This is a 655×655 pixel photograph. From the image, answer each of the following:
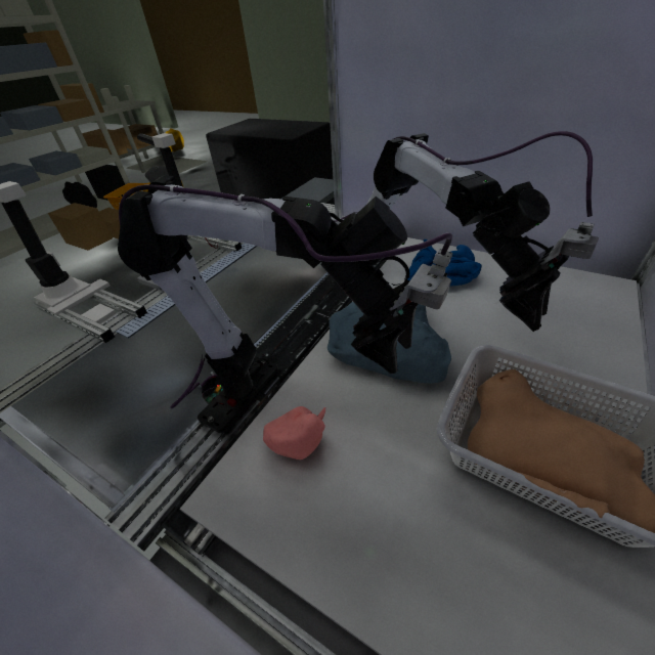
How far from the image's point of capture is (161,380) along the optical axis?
84.7 centimetres

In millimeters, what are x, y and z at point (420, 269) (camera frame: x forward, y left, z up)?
(464, -122, 76)

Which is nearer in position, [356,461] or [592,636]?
[592,636]

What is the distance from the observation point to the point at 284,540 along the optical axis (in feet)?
1.87

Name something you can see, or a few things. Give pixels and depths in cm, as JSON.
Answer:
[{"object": "white laundry basket", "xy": [484, 353], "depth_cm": 71.2}]

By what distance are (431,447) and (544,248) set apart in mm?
402

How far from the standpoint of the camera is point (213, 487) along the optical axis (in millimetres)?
643

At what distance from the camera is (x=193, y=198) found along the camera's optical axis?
479mm

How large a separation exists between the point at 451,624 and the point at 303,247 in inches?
21.55

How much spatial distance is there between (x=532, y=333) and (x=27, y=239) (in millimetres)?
1389

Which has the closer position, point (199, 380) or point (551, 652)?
point (551, 652)

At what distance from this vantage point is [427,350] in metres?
0.74

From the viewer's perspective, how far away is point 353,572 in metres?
0.53

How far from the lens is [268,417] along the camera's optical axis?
0.75 meters

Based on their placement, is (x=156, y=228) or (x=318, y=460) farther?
(x=318, y=460)

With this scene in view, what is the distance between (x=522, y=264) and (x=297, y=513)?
57.3cm

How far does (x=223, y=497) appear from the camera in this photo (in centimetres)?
62.8

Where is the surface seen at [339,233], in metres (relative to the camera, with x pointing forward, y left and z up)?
(0.464, -0.016, 0.124)
